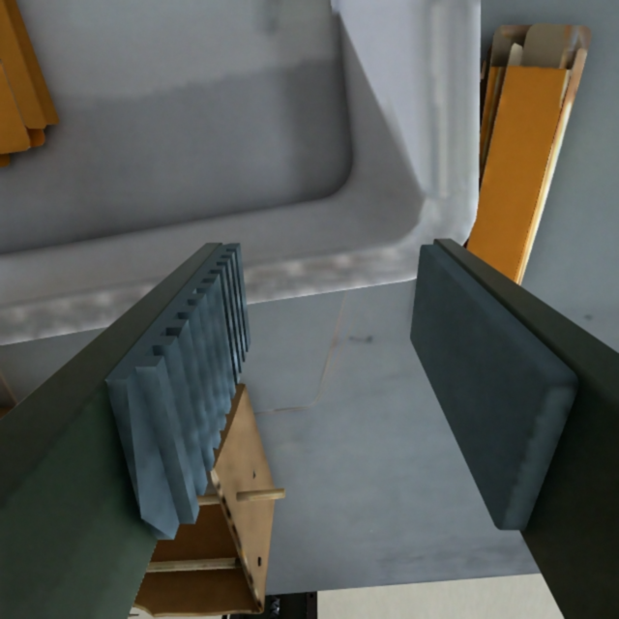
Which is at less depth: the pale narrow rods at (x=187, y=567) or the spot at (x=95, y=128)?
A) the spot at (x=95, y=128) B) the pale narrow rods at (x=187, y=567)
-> A
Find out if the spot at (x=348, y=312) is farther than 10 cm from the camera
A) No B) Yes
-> B
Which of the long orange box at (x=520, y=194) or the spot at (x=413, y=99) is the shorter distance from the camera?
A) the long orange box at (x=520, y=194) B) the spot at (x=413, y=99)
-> B
